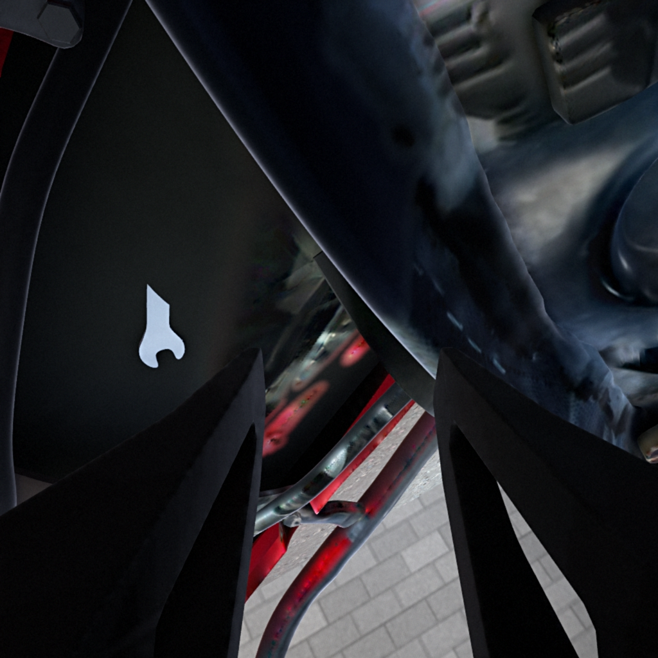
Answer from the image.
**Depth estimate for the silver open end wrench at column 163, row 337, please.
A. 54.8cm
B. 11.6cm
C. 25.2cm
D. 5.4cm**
C.

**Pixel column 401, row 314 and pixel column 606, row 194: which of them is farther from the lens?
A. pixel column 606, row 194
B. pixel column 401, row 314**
A.

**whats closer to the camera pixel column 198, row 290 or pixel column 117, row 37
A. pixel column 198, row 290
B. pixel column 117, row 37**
B.

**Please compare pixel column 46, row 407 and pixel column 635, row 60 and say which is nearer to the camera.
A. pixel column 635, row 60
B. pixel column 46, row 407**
A.

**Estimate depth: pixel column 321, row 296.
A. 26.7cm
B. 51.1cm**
A.

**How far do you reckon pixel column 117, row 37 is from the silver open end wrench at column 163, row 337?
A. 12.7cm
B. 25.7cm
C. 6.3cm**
A.

